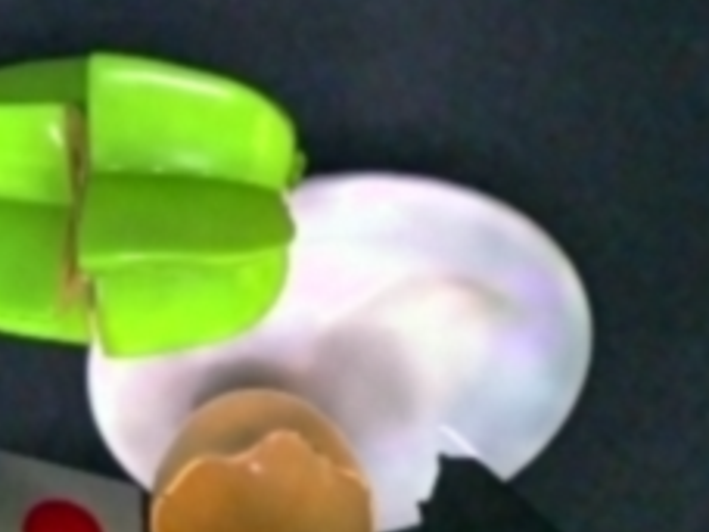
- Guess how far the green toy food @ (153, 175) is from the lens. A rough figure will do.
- 15 centimetres.
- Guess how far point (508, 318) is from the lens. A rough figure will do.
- 22 centimetres.
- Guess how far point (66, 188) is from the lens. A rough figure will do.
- 15 centimetres.
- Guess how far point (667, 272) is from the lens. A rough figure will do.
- 23 centimetres.
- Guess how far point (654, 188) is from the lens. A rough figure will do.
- 22 centimetres.
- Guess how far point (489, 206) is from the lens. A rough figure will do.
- 20 centimetres.
